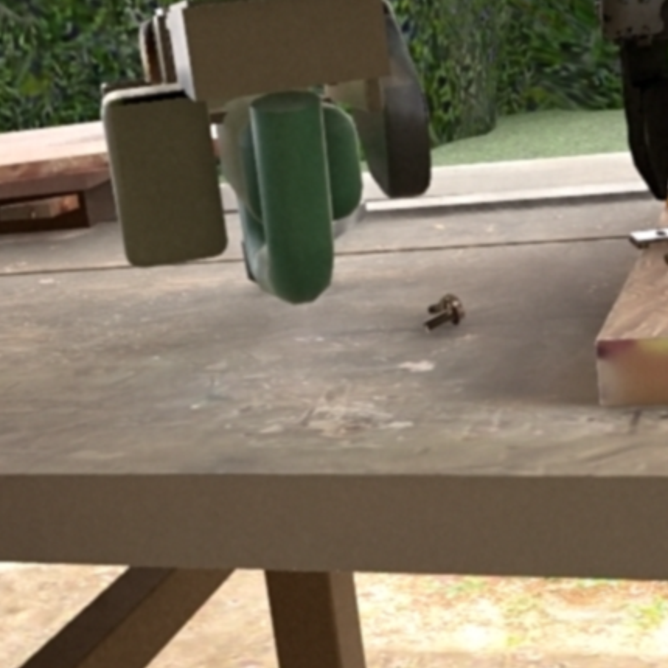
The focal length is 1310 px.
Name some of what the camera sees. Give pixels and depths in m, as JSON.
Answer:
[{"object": "l-shaped metal bracket", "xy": [446, 201], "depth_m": 0.938}, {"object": "red wooden board", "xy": [0, 156], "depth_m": 1.088}, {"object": "electric planer", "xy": [272, 114], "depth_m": 0.533}]

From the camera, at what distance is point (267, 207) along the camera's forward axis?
55.7 centimetres

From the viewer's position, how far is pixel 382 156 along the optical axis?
642 mm

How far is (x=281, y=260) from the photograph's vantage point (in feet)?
1.86

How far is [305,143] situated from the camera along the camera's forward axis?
0.54 m

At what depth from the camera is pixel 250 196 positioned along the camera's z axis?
592 mm

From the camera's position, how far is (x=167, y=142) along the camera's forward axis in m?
0.60

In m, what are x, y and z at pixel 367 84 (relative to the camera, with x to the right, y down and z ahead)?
(0.016, -0.117, 0.613)

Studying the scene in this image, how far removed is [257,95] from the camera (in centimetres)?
71.7

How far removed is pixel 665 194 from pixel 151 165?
9.16 inches

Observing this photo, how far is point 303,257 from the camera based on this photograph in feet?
1.84

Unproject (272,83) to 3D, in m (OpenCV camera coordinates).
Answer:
(-0.025, -0.103, 0.536)
